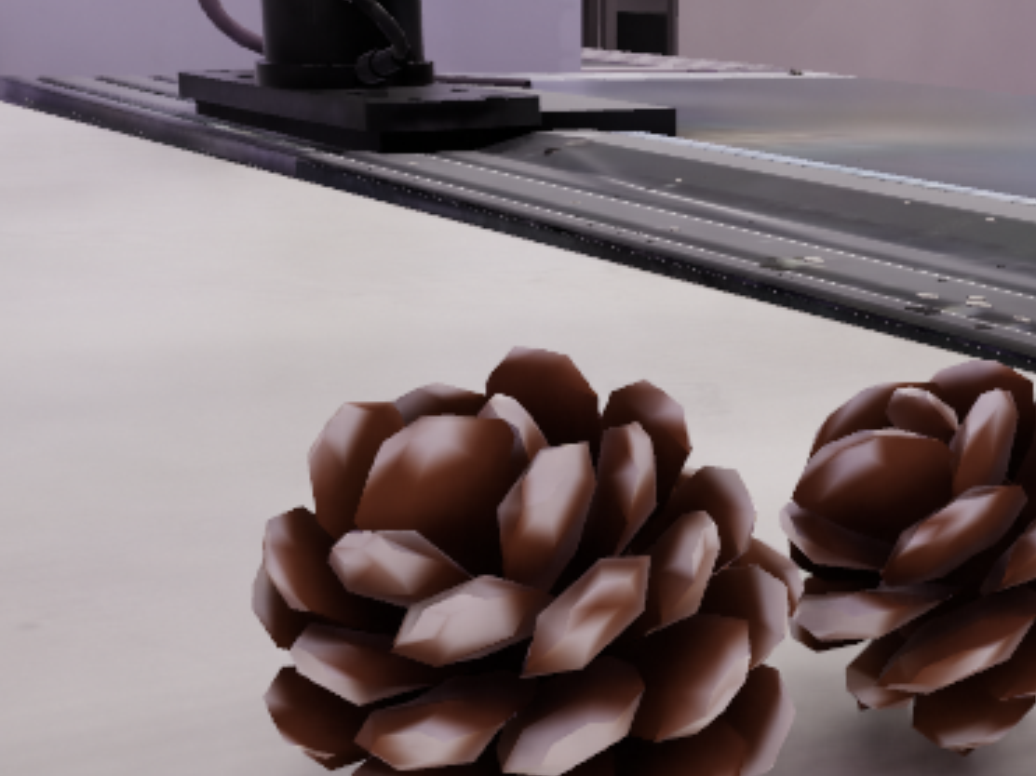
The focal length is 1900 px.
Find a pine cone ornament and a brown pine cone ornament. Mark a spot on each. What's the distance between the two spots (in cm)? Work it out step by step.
Pine cone ornament: at (987, 503), depth: about 16.0 cm
Brown pine cone ornament: at (456, 537), depth: about 13.5 cm
Difference in the image plane: about 4.1 cm
Depth difference = 16.0 - 13.5 = 2.5 cm
Total distance = sqrt(difference in the image plane^2 + depth difference^2) = sqrt(4.1^2 + 2.5^2) = 4.8 cm
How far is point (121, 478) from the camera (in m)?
0.263
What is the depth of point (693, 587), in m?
0.134
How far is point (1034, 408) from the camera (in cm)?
17.3
